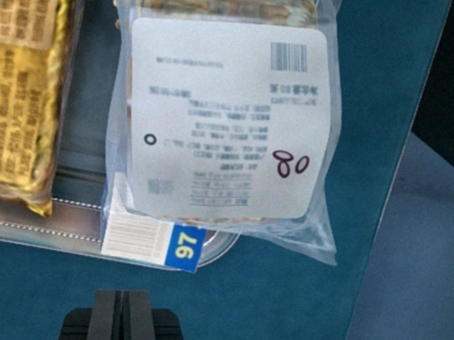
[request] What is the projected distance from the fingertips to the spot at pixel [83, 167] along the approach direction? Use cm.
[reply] About 16.9 centimetres.
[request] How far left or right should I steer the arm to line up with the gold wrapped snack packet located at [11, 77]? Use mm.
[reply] 45 millimetres left.
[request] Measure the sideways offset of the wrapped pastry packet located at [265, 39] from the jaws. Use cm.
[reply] 4.4 centimetres right.
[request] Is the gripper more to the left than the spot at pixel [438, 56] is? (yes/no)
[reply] Yes.
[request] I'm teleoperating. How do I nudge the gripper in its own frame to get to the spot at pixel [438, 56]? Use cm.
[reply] 23.4 centimetres right; 7.7 centimetres up; 29.9 centimetres forward.
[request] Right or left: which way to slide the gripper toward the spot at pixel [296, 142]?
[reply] Right.
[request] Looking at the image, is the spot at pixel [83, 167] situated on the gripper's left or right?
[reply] Left.
